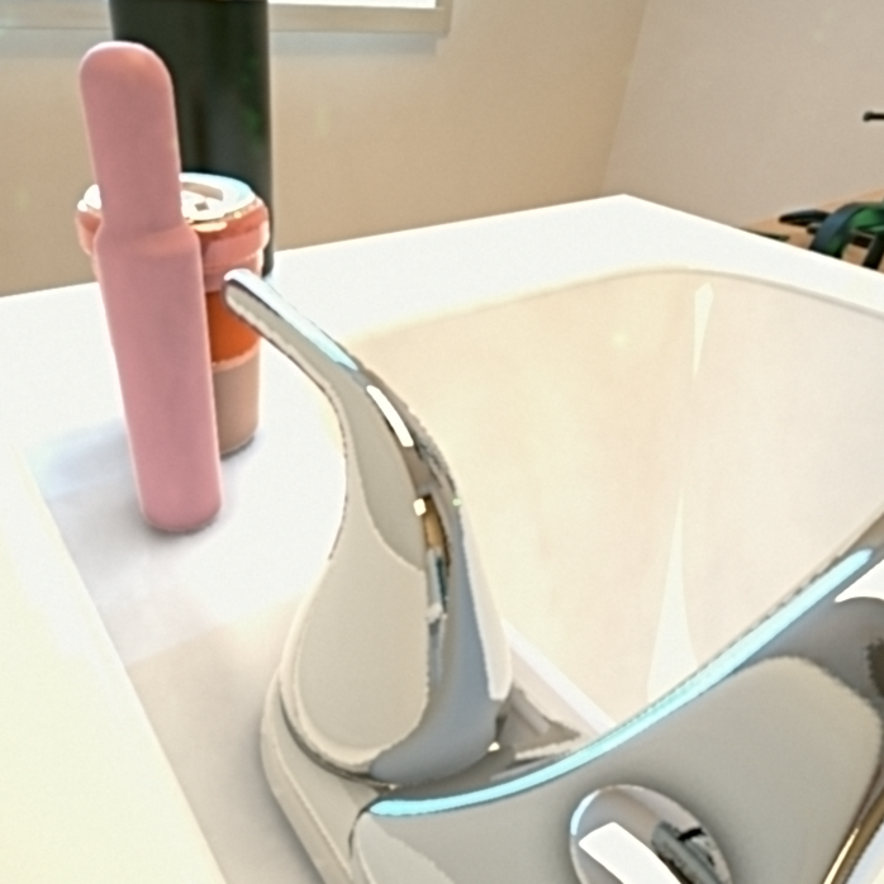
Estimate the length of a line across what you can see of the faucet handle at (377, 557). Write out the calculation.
True size ≈ 7.0 cm
Endpoints: (345, 348), (412, 783)
Size in pixels = √((412 − 345)² + (783 − 348)²) = 440 px
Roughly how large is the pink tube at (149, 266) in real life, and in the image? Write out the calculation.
True size ≈ 10.8 cm
Endpoints: (110, 43), (196, 528)
Size in pixels = √((196 − 110)² + (528 − 43)²) = 493 px
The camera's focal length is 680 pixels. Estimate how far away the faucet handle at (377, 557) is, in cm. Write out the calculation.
Distance = focal length × true size / size in pixels = 680 × 7.0 / 440 = 10.8 cm
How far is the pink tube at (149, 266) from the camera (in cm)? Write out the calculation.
Distance = focal length × true size / size in pixels = 680 × 10.8 / 493 = 14.9 cm
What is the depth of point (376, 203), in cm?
184.1
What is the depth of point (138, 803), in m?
0.063
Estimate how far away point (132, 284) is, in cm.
14.2
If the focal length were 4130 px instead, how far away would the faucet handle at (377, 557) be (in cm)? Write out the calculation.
Distance = focal length × true size / size in pixels = 4130 × 7.0 / 440 = 65.7 cm
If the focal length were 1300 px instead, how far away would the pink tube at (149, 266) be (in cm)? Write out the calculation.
Distance = focal length × true size / size in pixels = 1300 × 10.8 / 493 = 28.5 cm
